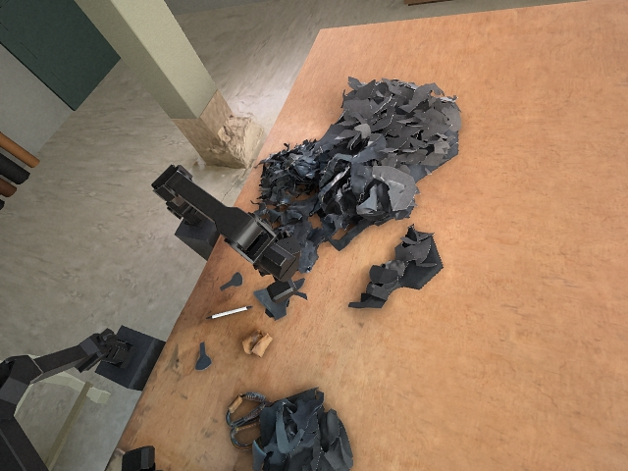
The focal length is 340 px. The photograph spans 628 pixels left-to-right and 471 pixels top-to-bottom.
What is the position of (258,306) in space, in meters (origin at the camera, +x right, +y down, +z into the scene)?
(-0.150, 0.192, 0.923)

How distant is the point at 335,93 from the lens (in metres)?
1.283

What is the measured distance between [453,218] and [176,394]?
0.841 meters

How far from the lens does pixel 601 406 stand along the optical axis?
61.5 centimetres

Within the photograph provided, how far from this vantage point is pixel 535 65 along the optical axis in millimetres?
1065

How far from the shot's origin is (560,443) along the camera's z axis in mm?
607

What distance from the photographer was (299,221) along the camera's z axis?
1009 millimetres

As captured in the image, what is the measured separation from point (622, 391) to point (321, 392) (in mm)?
565

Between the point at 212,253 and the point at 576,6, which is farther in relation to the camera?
the point at 576,6

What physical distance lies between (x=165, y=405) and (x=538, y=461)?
0.811 m

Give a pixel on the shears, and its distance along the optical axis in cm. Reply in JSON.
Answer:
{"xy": [238, 398], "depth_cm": 79.6}

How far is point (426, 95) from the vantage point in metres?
1.071

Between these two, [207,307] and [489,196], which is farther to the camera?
[207,307]

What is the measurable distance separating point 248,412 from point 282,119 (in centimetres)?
99.3

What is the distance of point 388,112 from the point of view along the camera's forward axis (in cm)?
108.4

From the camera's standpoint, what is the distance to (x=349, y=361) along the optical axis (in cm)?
78.2

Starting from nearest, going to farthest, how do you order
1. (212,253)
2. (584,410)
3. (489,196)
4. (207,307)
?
(584,410)
(489,196)
(207,307)
(212,253)

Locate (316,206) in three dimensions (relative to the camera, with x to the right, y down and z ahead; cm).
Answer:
(0.7, -8.7, 102.7)
